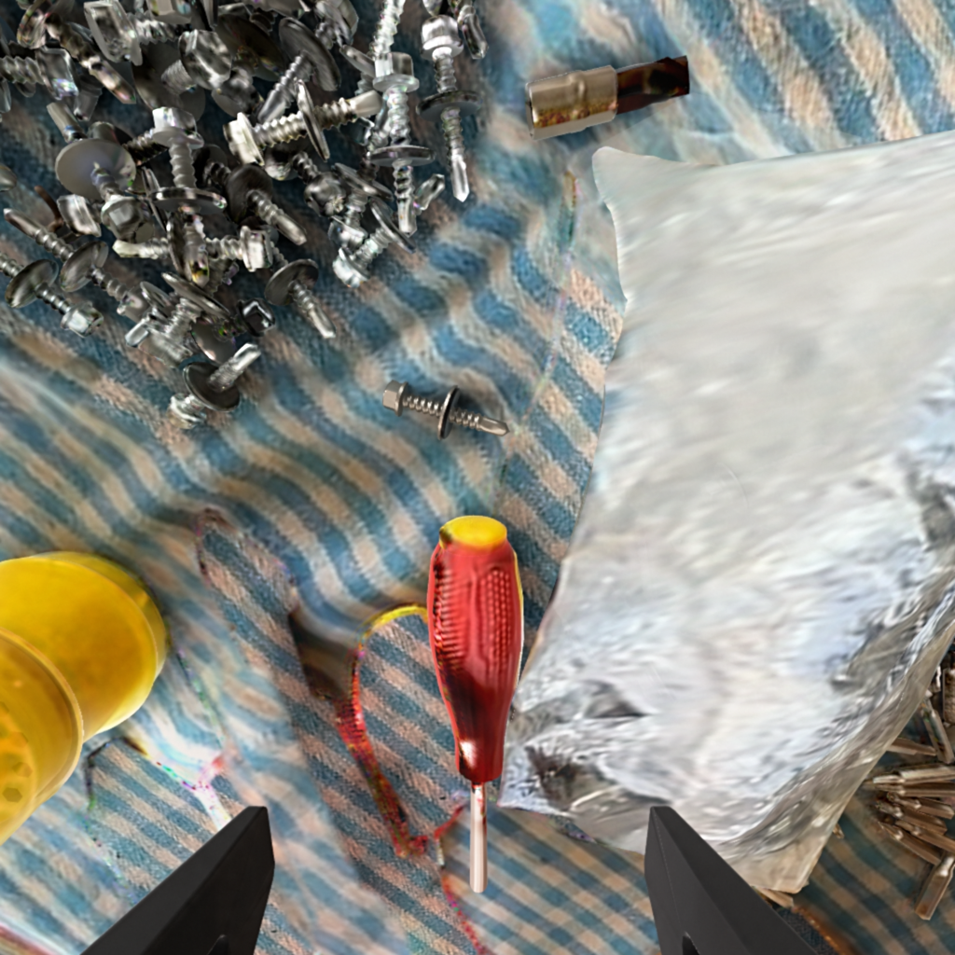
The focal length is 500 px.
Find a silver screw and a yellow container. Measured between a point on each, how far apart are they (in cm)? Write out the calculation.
Silver screw: pixel (391, 399), depth: about 12.0 cm
Yellow container: pixel (128, 653), depth: about 13.0 cm
Difference in the image plane: about 9.4 cm
Depth difference = 13.0 - 12.0 = 1.0 cm
Distance = sqrt(difference in the image plane^2 + depth difference^2) = sqrt(9.4^2 + 1.0^2) = 9.5 cm
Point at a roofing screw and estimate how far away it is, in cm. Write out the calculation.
Position in the image: (446, 33)
Opposite edges: (416, 105), (478, 109)
Span in the image = sqrt((478 - 416)^2 + (109 - 105)^2) = 62 px
True span: about 1.3 cm
Distance from the camera = focal length * true span / span in the image = 500 * 1.3 / 62 = 10.5 cm
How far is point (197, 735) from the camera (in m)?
0.156
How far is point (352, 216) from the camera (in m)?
0.110
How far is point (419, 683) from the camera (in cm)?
15.1
